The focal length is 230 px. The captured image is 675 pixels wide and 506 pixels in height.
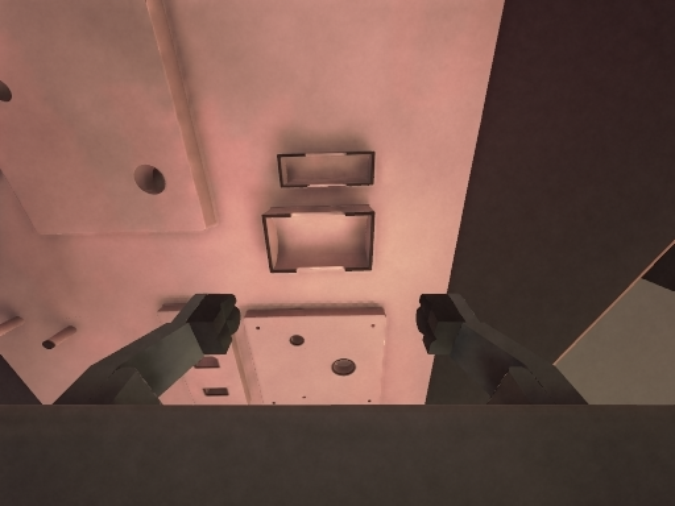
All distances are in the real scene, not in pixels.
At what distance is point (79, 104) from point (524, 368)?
21.7cm

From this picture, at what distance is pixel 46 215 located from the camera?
0.451 ft

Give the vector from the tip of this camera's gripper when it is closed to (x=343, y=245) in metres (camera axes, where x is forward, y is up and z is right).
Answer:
(0.060, 0.027, 0.008)

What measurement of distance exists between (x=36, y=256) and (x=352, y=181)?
0.759ft

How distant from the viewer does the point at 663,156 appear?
0.474ft

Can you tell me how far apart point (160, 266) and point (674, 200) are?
364 mm

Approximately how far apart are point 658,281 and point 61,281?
509mm

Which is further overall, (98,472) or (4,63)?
(4,63)

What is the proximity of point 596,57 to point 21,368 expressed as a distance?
0.49 m

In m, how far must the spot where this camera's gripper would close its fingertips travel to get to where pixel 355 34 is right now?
0.13

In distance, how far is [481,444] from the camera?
4.1 cm

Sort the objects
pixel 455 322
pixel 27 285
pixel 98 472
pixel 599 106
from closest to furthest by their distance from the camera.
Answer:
pixel 98 472 < pixel 455 322 < pixel 599 106 < pixel 27 285

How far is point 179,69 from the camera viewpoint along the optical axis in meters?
0.12

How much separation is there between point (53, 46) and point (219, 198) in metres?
0.09

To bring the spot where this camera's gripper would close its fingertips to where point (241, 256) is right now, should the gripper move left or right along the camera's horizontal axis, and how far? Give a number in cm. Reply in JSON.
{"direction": "left", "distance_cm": 6.5}

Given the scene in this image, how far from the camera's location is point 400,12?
0.367 feet

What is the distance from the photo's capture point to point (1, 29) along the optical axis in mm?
103

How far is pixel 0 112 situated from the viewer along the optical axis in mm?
116

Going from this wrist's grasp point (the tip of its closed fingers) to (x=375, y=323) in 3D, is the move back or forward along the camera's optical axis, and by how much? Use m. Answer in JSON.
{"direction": "forward", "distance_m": 0.079}

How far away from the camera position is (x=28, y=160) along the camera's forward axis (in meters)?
0.12

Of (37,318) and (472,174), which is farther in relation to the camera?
(37,318)

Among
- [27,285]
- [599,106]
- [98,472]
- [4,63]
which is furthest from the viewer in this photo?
[27,285]

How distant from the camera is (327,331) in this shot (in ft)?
0.59

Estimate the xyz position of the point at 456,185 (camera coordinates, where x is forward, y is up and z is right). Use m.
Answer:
(0.145, 0.043, 0.076)

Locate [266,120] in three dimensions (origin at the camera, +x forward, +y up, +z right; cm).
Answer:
(13.0, 7.6, -4.0)

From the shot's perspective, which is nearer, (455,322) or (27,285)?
(455,322)

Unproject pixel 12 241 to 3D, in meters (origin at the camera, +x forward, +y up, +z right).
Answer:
(0.159, 0.008, -0.227)
